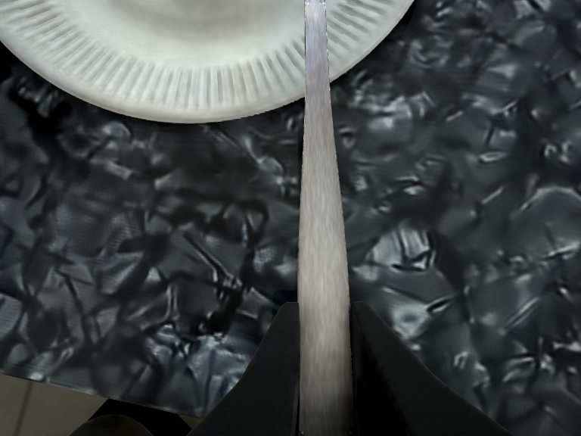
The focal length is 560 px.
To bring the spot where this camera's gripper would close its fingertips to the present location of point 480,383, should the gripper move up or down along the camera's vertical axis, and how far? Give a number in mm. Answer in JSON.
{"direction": "down", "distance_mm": 35}

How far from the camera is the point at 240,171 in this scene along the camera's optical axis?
0.672ft

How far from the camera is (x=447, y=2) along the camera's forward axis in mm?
216

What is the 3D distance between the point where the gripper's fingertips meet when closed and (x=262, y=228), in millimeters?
92

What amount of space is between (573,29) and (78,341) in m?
0.216

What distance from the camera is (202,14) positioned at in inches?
8.41

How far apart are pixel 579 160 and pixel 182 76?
0.486 feet

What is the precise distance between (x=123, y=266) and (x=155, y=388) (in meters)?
0.044

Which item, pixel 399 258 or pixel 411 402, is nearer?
pixel 411 402

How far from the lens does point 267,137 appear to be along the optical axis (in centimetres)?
20.7

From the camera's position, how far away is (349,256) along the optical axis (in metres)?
0.200

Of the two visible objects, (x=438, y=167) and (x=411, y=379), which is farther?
(x=438, y=167)

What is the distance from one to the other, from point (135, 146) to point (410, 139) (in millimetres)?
101

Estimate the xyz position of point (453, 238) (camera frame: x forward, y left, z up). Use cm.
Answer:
(20.1, -5.8, -0.7)

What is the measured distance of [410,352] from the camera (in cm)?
8.4

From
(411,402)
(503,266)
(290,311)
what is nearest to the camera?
(411,402)

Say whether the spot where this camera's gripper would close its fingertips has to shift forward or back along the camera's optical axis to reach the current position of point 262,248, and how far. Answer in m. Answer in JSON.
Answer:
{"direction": "forward", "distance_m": 0.088}

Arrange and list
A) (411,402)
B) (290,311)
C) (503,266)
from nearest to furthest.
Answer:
(411,402), (290,311), (503,266)

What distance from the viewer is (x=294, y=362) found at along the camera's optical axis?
81 mm

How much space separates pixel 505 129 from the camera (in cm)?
20.7

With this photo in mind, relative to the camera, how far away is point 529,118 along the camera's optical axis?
0.208 m

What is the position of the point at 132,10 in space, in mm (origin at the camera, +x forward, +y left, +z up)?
(214, 60, 79)

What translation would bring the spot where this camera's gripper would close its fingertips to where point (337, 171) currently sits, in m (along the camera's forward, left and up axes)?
(0.008, -0.003, 0.032)

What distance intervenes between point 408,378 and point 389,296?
12.3cm

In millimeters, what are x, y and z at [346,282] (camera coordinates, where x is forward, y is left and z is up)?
(112, -11, -13)

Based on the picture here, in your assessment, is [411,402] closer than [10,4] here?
Yes

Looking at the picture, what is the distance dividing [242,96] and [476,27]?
0.094m
